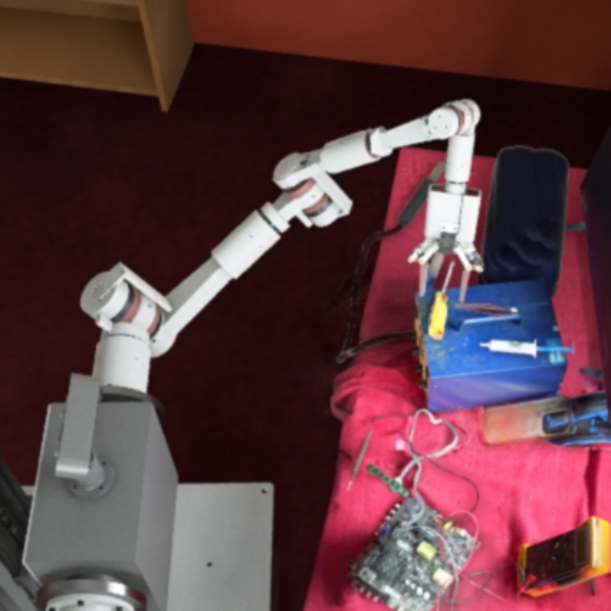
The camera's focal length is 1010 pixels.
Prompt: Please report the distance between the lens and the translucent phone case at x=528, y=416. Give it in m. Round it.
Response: Its depth is about 1.8 m.

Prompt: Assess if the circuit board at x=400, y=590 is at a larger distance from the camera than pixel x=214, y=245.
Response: No.

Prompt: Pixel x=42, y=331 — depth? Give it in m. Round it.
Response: Close to 2.9 m.

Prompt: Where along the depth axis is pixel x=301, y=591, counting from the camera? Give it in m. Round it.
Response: The camera is 2.4 m from pixel x=301, y=591.

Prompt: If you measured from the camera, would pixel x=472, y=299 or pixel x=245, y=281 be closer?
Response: Pixel x=472, y=299, it seems.

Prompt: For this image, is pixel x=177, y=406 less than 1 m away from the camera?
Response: No.

